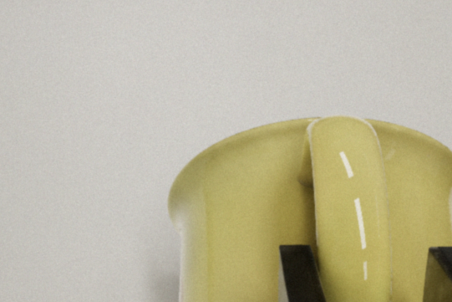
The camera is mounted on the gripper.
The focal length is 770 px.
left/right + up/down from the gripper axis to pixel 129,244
Left by 0.068 m, down by 0.039 m
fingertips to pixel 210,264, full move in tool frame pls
Left by 0.036 m, down by 0.010 m, forward by 0.036 m
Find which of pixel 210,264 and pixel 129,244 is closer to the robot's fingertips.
Pixel 210,264
